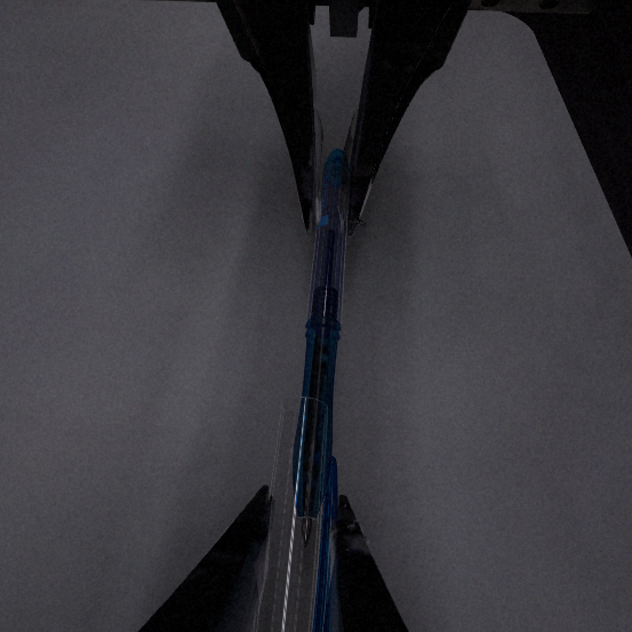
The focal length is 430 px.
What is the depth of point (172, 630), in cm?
6.4
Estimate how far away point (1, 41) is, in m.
0.316
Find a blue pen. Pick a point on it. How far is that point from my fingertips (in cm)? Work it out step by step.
Where the fingertips would meet: pixel (303, 511), depth ≈ 10.2 cm
Blue pen: pixel (328, 246), depth ≈ 13.7 cm
Ahead = object depth − fingertip depth = 13.7 − 10.2 = 3.5 cm
Right of the fingertips ≈ 0.6 cm
Down from the fingertips ≈ -6.7 cm
Total distance = √(ahead² + right² + down²) = √(3.5² + 0.6² + (-6.7)²) = 7.6 cm
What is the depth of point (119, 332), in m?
0.183
